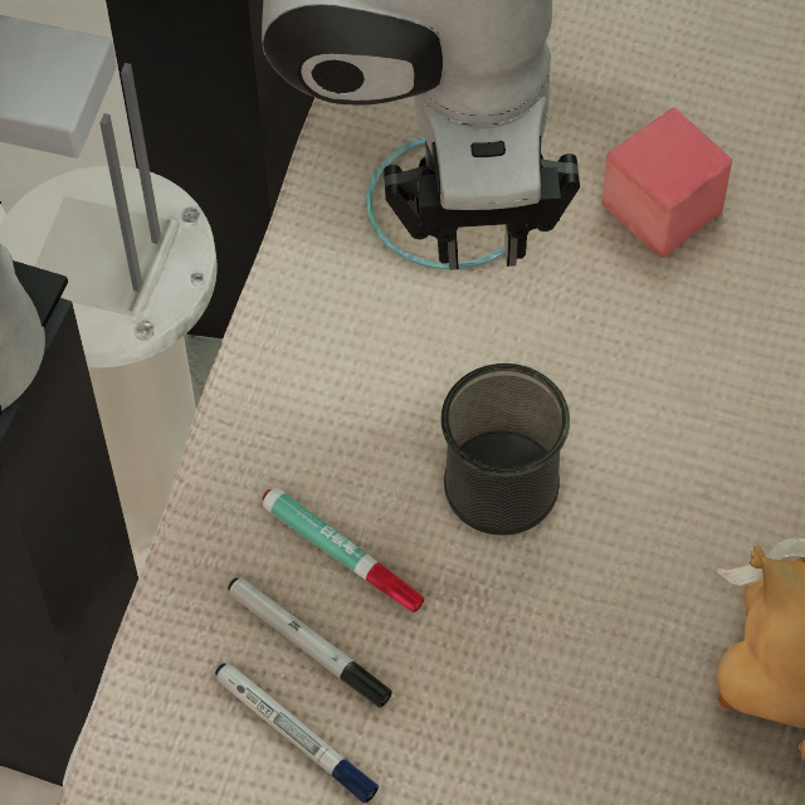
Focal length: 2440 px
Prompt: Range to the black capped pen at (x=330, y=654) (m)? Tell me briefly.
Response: The black capped pen at (x=330, y=654) lies at roughly 1.70 m from the camera.

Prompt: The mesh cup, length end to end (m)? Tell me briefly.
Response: The actual length of the mesh cup is close to 0.13 m.

